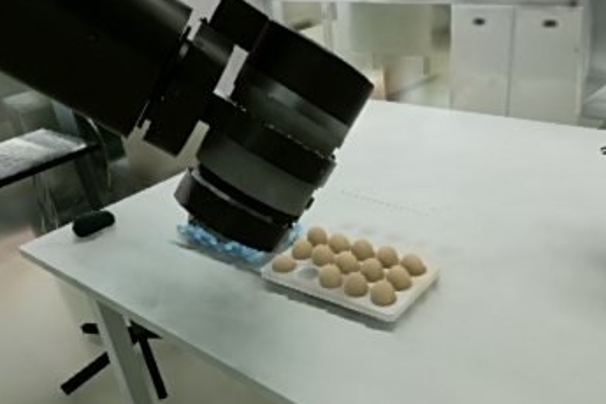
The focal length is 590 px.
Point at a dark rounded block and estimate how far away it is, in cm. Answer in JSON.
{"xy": [93, 223], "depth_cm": 130.7}
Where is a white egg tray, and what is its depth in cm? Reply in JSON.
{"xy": [362, 304], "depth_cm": 95.5}
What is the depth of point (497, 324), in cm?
92.8
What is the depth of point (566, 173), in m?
1.380
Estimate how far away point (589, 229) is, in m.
1.151
